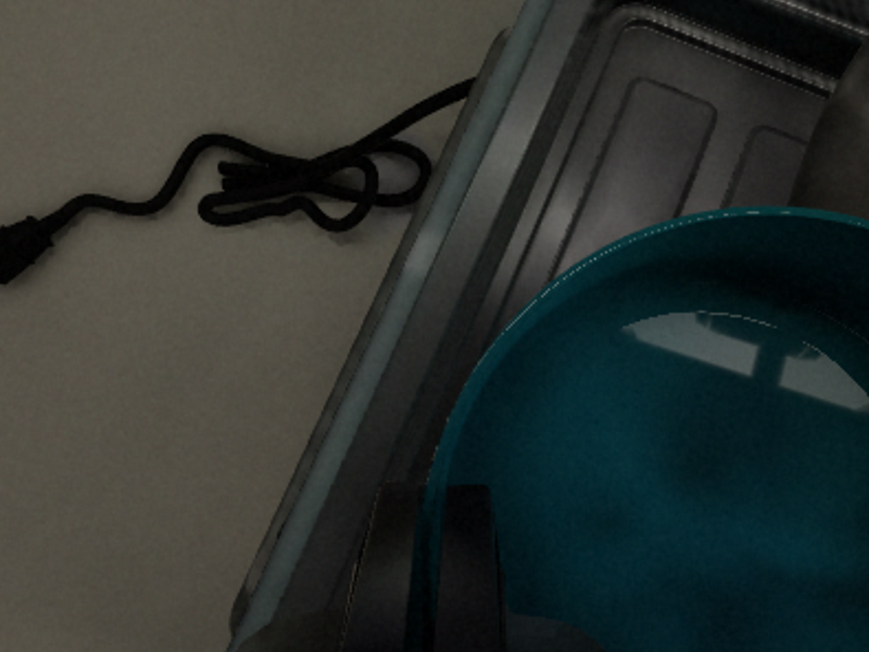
Would the black power cord at (7, 261) remain out ahead of the end effector after it moves 38 centimeters forward? Answer in JSON.
Answer:
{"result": false}
The gripper needs to line up with the black power cord at (7, 261); what side-to-side move does that take? I need it in centimeters. Answer in JSON. Count right as positive.
Answer:
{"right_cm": -27.1}
Please tell me how far I should go up or down in the gripper's frame to center on the black power cord at (7, 261). I need it in centimeters. Answer in JSON. Positive means up.
Answer:
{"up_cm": 2.0}
